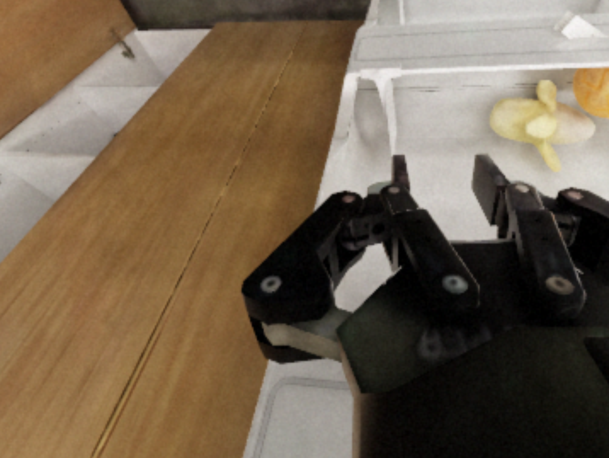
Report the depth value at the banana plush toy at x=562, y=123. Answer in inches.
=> 11.5
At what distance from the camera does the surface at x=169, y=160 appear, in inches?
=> 33.1
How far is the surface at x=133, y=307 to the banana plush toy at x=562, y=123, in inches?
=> 27.9
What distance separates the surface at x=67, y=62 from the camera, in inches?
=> 46.9
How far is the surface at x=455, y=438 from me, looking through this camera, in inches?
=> 1.6
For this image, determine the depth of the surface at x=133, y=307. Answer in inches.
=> 25.5
